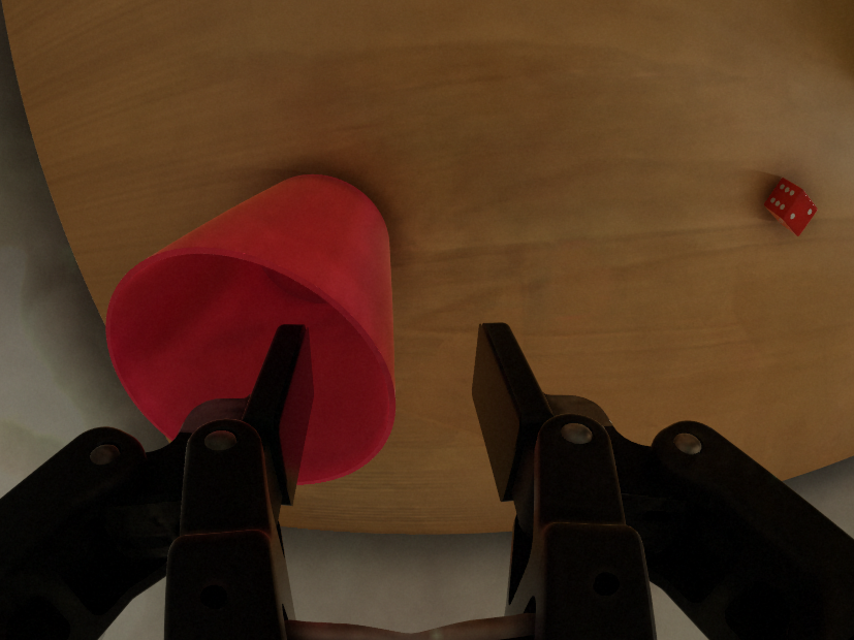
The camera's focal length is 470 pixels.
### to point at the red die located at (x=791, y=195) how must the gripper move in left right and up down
Right 158 millimeters and up 39 millimeters.

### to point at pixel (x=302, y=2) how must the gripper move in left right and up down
Left 30 millimeters and up 94 millimeters.

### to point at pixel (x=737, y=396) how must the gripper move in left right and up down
Right 190 millimeters and down 75 millimeters.

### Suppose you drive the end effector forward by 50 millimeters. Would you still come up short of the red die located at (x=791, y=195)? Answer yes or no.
No.

